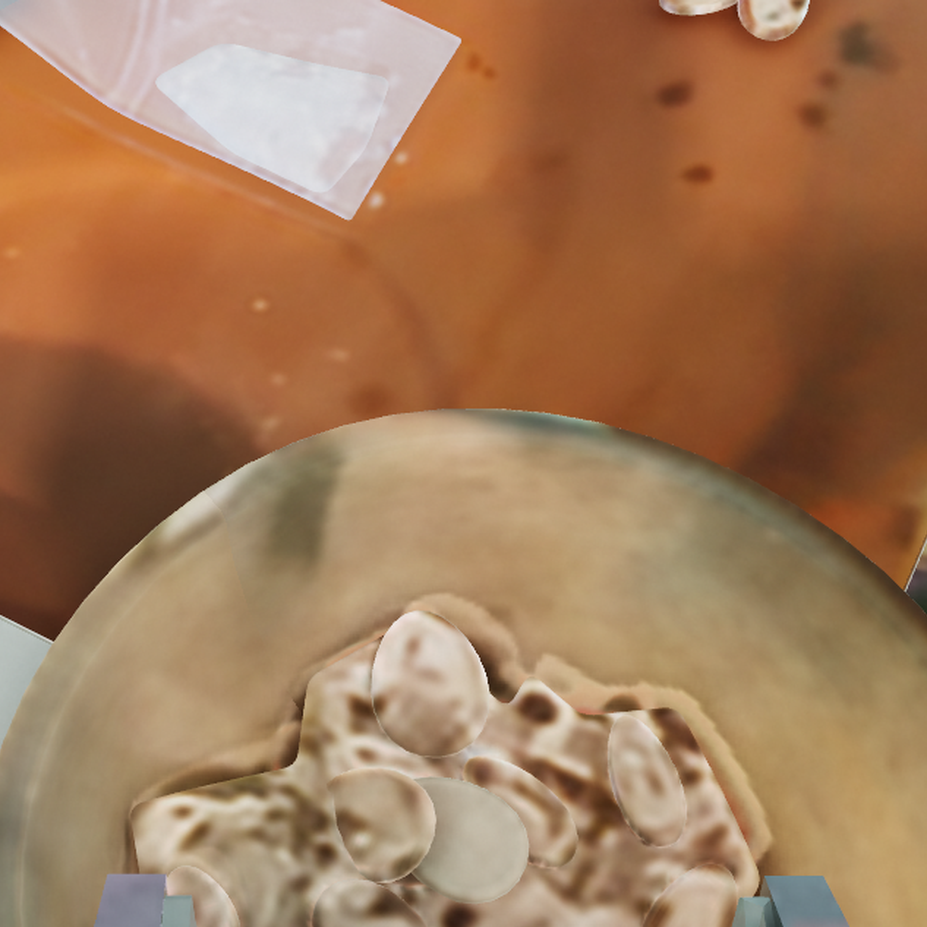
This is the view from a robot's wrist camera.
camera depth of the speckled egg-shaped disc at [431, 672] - 16.8 cm
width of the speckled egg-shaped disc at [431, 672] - 1.3 cm
